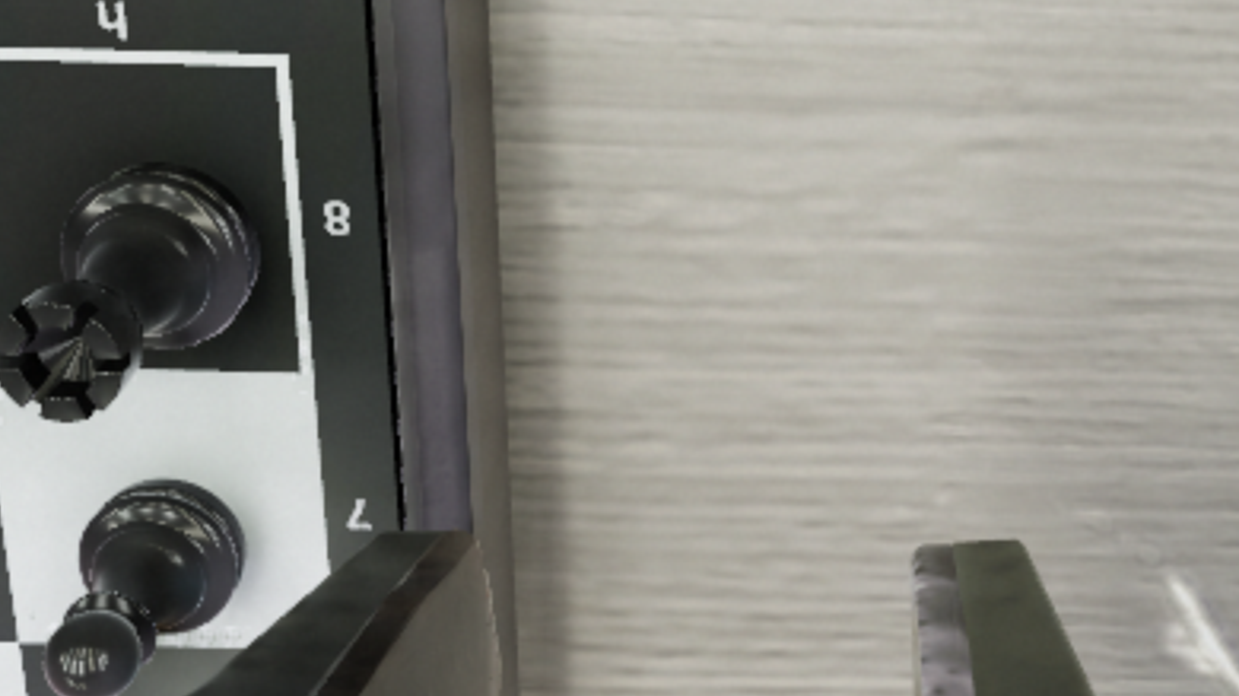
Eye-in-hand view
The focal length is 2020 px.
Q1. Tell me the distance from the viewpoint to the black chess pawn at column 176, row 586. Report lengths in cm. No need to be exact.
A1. 20

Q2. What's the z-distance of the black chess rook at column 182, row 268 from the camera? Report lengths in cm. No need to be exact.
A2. 19

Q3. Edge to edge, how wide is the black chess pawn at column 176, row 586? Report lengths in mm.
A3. 14

